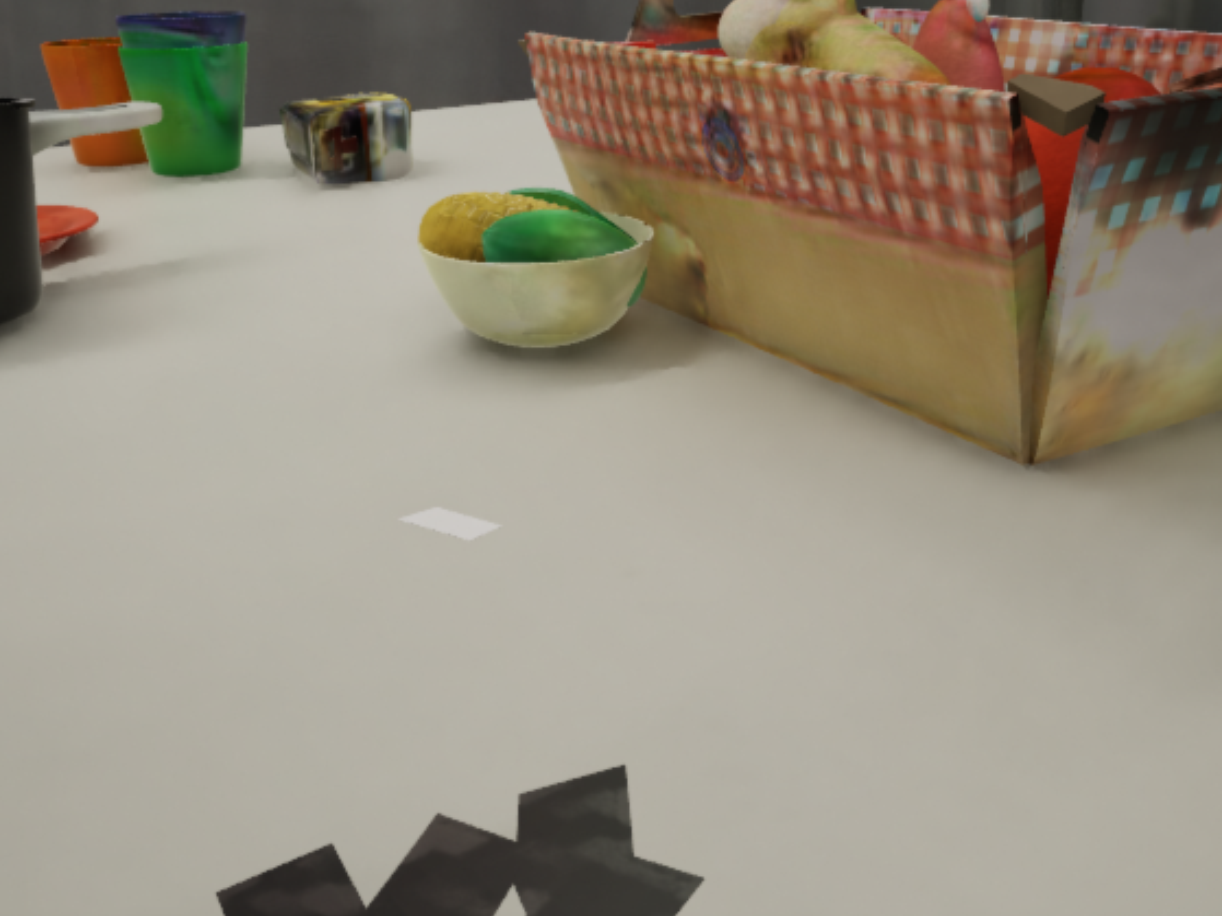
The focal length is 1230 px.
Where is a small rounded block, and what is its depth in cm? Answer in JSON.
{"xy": [357, 145], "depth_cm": 72.7}
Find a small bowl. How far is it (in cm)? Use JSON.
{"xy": [508, 307], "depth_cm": 40.3}
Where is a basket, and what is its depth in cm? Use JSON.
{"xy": [1214, 267], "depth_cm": 31.9}
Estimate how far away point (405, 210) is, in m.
0.658
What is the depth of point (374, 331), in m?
0.451
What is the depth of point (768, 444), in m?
0.342
